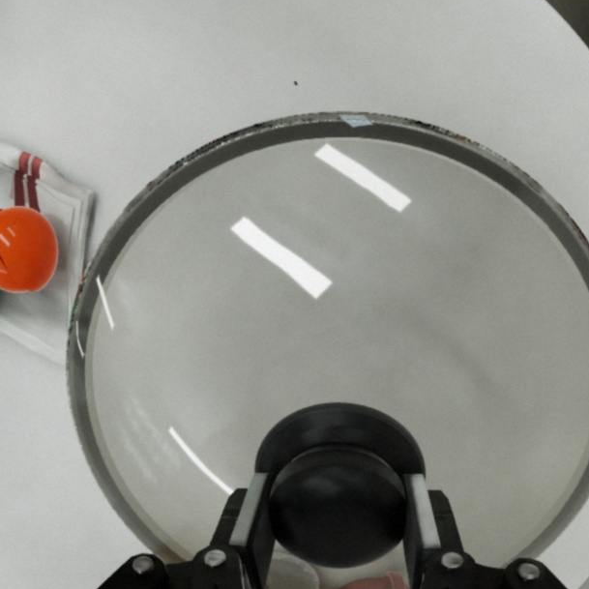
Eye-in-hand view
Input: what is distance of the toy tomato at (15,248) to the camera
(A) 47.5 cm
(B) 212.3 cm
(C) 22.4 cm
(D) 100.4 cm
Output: (C)
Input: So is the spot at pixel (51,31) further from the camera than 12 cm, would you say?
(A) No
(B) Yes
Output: (B)
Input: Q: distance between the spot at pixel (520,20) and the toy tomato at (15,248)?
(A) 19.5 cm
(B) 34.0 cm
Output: (B)
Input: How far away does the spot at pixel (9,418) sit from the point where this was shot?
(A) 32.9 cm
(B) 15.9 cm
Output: (A)
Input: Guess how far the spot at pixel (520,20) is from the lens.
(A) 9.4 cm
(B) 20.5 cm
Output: (B)
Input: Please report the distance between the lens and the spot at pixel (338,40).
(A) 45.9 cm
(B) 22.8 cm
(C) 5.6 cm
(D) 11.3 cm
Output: (B)
